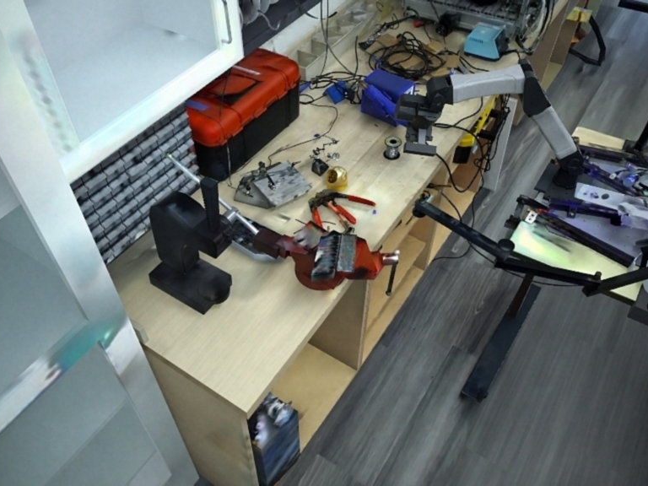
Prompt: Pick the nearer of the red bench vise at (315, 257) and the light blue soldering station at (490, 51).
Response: red bench vise

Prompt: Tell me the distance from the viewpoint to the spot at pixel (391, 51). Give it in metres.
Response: 2.2

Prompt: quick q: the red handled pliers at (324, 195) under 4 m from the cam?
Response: Yep.

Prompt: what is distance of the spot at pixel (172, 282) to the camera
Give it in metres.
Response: 1.4

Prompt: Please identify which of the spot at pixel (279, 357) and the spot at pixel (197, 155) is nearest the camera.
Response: spot at pixel (279, 357)

